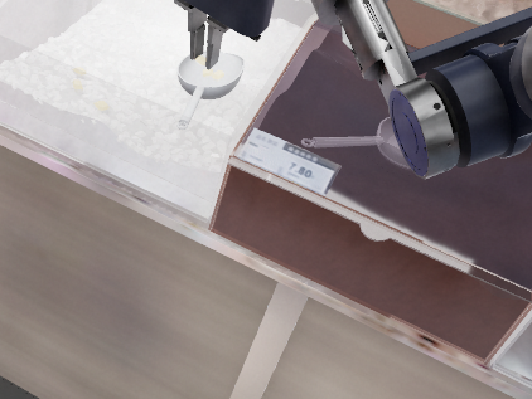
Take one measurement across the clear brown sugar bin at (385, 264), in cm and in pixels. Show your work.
True span: about 33.7 cm
Edges: (216, 199), (510, 334)
Span in pixels = sqrt((510 - 216)^2 + (334 - 199)^2) = 324 px
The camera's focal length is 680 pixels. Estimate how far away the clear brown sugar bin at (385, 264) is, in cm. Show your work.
Depth = focal length * true span / span in pixels = 680 * 33.7 / 324 = 70.7 cm
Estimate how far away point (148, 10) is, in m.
1.006
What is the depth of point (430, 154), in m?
0.483
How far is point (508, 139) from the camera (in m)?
0.483
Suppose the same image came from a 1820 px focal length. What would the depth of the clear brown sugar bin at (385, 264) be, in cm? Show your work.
Depth = focal length * true span / span in pixels = 1820 * 33.7 / 324 = 189.3 cm
